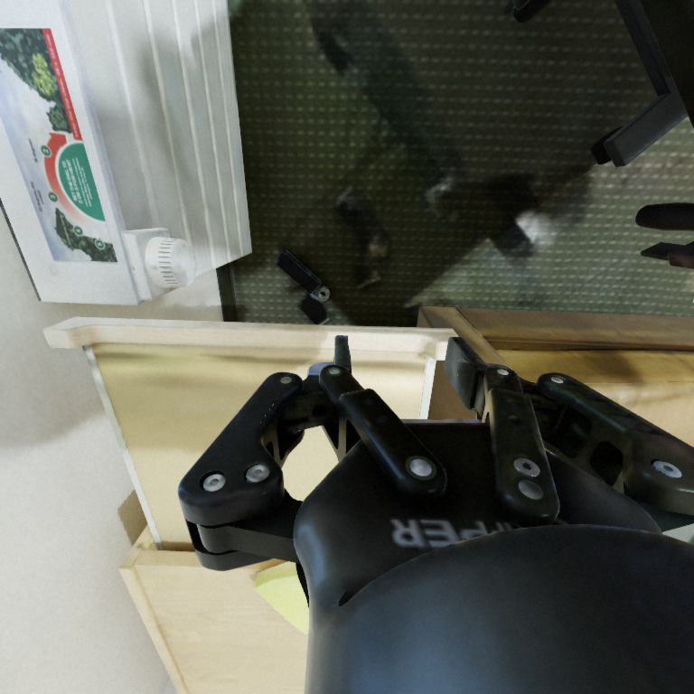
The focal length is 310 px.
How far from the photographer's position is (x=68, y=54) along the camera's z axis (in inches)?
10.97

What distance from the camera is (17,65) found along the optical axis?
11.14 inches

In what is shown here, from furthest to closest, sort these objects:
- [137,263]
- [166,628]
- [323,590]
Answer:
[166,628] > [137,263] > [323,590]

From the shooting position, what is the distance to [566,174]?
81.4 cm

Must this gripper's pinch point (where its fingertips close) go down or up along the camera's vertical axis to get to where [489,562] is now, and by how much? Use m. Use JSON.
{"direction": "down", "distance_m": 0.025}

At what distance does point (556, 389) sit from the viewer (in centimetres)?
11.3

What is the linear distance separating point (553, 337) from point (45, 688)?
1046mm

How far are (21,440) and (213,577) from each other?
11.36 inches

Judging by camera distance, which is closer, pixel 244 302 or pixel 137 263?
pixel 137 263

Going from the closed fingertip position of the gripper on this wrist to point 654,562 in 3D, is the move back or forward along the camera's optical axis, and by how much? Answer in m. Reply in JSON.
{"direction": "back", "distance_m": 0.137}

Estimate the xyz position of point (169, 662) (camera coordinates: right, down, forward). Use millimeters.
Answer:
(-283, 504, 491)

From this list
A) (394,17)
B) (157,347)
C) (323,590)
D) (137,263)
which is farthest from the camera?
(394,17)

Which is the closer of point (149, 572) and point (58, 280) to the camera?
point (58, 280)

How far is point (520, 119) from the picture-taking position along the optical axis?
0.769m

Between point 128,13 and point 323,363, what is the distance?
1.615 ft

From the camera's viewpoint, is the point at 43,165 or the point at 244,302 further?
the point at 244,302

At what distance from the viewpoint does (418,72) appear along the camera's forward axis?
2.419ft

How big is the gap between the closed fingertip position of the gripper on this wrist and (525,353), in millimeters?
617

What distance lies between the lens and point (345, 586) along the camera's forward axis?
55 mm

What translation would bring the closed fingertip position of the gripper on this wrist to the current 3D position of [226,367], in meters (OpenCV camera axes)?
(-0.150, 0.020, 0.141)

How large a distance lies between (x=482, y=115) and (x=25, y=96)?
86.8cm

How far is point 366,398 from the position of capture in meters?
0.096

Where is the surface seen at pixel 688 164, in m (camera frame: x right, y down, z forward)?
(0.882, -0.473, 0.795)

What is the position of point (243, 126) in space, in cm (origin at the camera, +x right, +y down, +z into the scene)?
(-26.7, -57.0, 79.3)

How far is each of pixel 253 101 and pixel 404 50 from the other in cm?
38.1

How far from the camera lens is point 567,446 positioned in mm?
117

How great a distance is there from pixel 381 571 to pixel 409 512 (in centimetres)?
1.4
